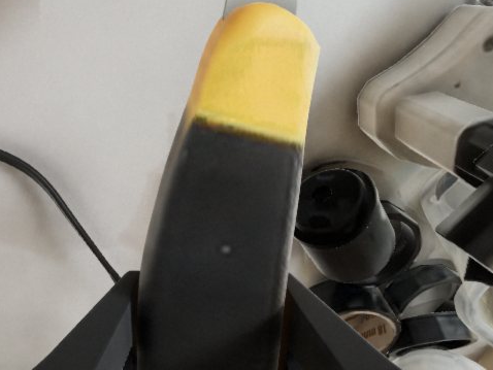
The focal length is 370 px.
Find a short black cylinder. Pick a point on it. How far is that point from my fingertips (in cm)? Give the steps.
Where the fingertips would meet: pixel (207, 292), depth ~ 8.3 cm
Short black cylinder: pixel (332, 230), depth ~ 12.3 cm
Ahead = object depth - fingertip depth = 12.3 - 8.3 = 4.0 cm
Right of the fingertips ~ 4.3 cm
Down from the fingertips ~ -0.7 cm
Total distance = sqrt(ahead**2 + right**2 + down**2) = sqrt(4.0**2 + 4.3**2 + (-0.7)**2) = 5.9 cm
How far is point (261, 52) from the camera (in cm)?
5.0
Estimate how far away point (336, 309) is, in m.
0.16
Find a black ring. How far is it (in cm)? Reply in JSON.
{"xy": [446, 335], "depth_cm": 15.7}
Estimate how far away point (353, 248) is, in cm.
12.4
